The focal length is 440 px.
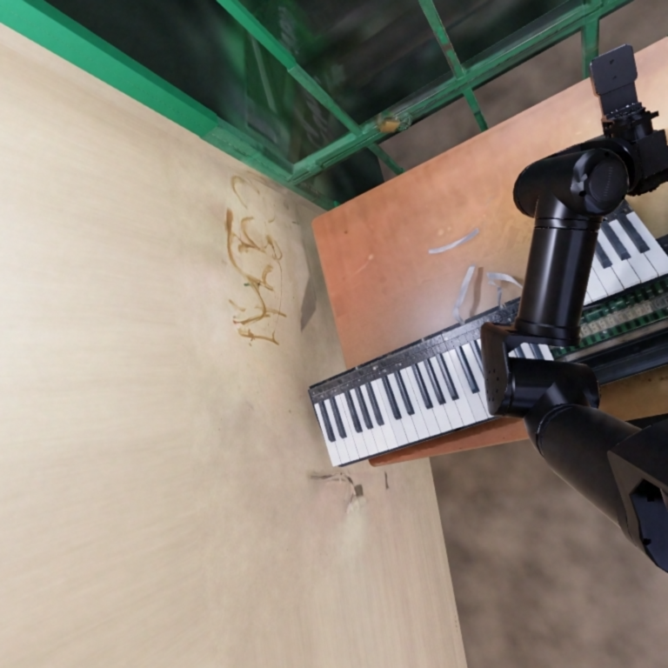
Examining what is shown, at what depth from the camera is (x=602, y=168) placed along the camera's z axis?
0.49 m

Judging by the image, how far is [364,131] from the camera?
967mm

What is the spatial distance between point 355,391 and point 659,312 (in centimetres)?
55.7

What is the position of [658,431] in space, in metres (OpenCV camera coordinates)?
(0.228, 0.069, 0.311)

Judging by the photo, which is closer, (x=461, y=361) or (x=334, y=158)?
(x=461, y=361)

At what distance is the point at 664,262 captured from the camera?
0.68m

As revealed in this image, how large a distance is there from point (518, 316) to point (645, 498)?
30.5 centimetres

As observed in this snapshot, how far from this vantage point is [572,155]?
0.52m

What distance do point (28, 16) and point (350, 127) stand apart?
0.56 metres

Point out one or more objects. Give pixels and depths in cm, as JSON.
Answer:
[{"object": "green metal grille", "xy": [461, 79], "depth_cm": 86.9}]

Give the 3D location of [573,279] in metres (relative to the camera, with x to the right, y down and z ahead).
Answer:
(0.290, -0.066, 0.536)

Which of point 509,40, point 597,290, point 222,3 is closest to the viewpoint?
point 222,3

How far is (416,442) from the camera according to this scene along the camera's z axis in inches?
36.02

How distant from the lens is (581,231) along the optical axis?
1.717 ft

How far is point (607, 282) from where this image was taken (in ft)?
2.35

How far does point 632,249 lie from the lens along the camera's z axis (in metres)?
0.72

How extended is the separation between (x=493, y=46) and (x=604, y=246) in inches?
17.04

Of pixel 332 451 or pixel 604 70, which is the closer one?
pixel 604 70
